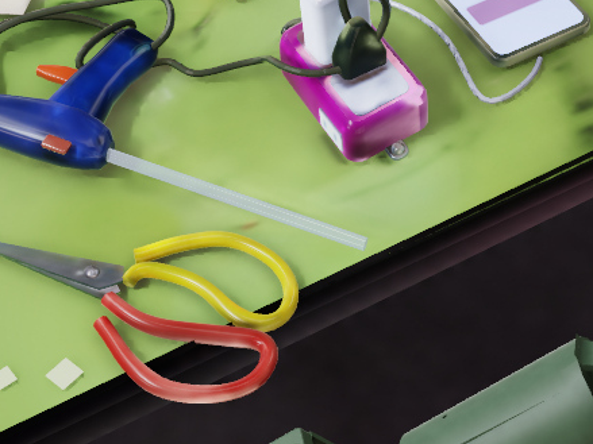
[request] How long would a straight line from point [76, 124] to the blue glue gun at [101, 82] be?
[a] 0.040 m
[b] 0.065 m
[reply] a
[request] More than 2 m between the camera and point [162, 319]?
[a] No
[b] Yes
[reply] a
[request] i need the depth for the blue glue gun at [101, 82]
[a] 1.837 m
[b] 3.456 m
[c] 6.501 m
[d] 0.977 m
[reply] d
